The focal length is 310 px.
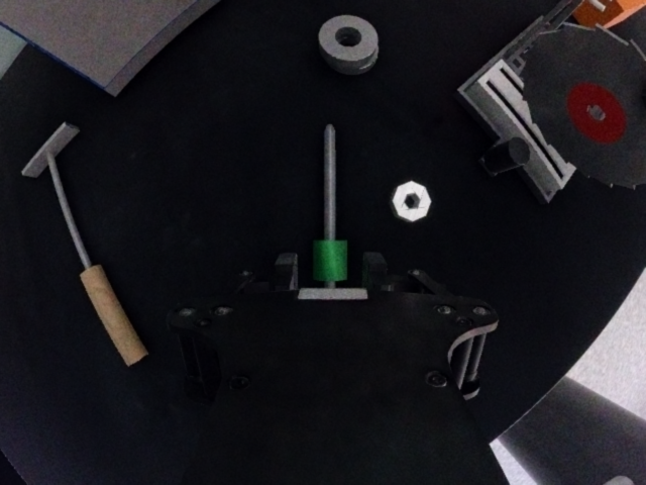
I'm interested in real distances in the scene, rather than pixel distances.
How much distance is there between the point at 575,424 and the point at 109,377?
1.731 feet

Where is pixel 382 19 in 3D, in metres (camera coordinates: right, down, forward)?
(0.043, -0.160, 0.182)

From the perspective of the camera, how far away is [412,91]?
7.23 inches

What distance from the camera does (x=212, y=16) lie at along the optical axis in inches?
7.16

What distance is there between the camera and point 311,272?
0.617 feet

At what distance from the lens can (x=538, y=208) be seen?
0.186 metres

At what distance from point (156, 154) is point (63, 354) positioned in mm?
193

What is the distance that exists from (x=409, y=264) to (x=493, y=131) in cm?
10.5

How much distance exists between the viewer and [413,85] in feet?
0.602

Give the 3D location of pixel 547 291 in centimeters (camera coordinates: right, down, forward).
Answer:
(16.7, 3.6, 18.8)

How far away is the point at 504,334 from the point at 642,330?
1.722 m

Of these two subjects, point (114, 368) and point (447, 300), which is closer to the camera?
point (447, 300)

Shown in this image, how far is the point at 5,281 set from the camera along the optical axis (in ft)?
0.623

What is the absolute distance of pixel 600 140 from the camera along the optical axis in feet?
0.352

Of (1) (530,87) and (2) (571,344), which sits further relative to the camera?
(2) (571,344)

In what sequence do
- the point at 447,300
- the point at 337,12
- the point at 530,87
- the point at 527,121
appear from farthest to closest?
the point at 337,12 > the point at 527,121 > the point at 530,87 > the point at 447,300

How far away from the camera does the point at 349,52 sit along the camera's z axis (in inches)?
6.25
